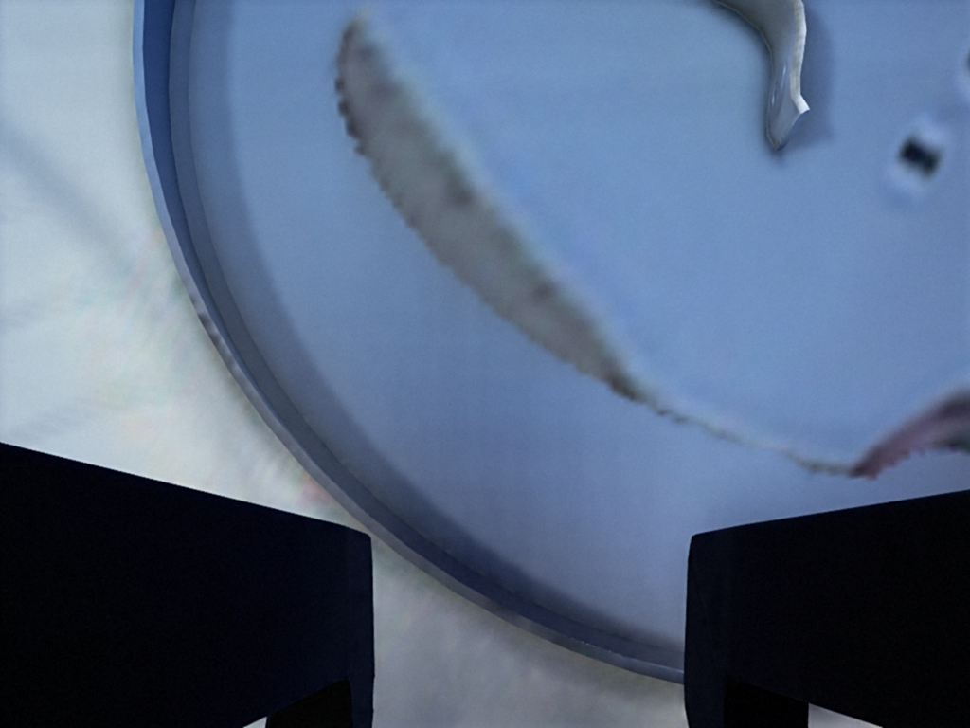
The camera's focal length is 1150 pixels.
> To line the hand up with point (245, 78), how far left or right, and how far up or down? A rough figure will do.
Left: 4 cm / up: 5 cm.
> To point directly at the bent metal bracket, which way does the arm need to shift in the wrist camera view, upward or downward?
Up.
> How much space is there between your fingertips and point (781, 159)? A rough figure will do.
11 cm.
